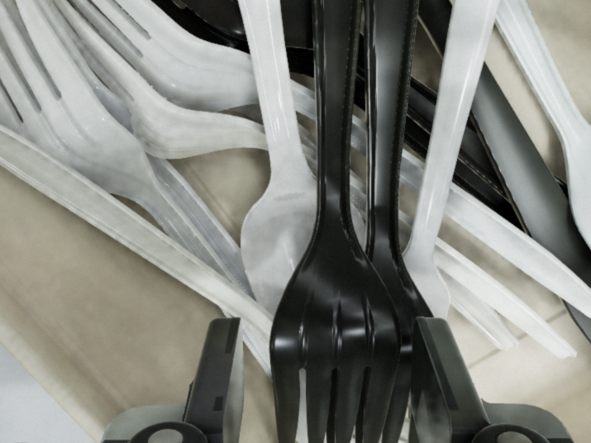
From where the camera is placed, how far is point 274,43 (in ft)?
0.448

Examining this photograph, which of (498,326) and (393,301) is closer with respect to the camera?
(393,301)

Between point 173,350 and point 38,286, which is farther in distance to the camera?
point 173,350

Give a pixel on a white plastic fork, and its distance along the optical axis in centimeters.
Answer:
(93, 132), 14.3 centimeters

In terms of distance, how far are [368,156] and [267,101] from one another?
0.026 meters

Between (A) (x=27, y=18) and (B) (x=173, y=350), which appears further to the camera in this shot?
(B) (x=173, y=350)

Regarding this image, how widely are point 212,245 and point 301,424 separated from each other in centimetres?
5.0

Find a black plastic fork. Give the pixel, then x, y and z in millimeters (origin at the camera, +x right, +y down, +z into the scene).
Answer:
(357, 310), at (13, 19, 149)

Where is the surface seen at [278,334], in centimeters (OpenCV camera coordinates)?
(-0.4, 2.4, 14.9)

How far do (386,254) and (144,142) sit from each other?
2.35 inches

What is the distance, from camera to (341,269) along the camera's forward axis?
5.91 inches

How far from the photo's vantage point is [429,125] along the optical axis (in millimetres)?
160

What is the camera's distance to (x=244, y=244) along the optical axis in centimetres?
16.8

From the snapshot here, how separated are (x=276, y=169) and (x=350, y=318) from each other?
0.117 ft

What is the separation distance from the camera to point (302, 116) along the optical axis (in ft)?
0.556

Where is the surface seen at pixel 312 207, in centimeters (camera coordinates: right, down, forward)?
(0.4, -0.3, 16.9)

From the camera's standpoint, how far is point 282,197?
163 millimetres

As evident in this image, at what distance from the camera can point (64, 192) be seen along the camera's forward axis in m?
0.151

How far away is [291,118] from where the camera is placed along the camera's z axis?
0.470 feet
